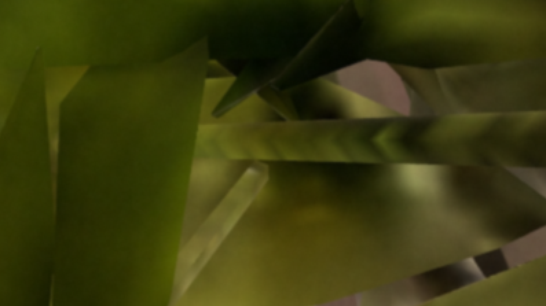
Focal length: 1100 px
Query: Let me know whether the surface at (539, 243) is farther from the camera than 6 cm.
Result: Yes.
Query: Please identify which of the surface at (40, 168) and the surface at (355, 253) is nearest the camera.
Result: surface at (40, 168)
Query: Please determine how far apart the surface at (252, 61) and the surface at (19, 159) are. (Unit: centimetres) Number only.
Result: 1.0
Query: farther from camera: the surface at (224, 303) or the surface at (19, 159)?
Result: surface at (224, 303)
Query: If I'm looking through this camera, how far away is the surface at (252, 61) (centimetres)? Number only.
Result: 3.4
